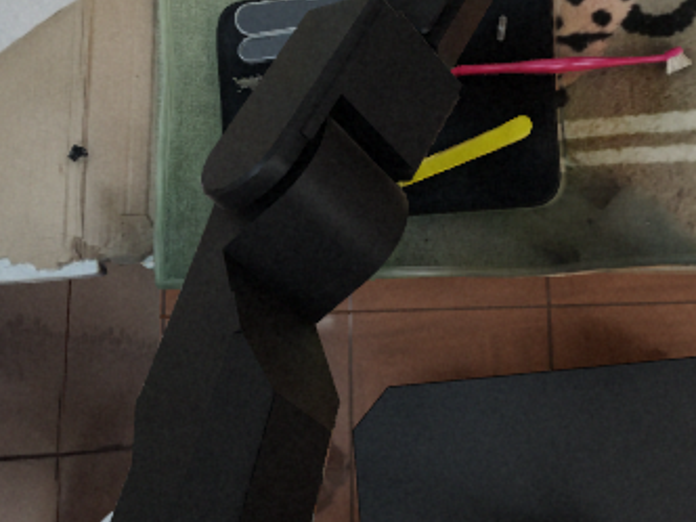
(1) How much greater is the camera distance to pixel 514,418 than to the yellow nail file near 435,166?
Solution: 0.55 m
(2) Compare pixel 286,353 with the black mat near 506,187: which one is closer to the camera?
Solution: Pixel 286,353
(3) Quick one: depth of the pink brush near 537,66?
Solution: 0.77 m
(4) Which is the more distant of pixel 99,162 and pixel 342,147?
Solution: Pixel 99,162
(5) Quick one: depth of pixel 581,151?
Solution: 0.78 m
(6) Which would the camera see as farther away: pixel 319,26 or pixel 189,407?
Solution: Pixel 319,26
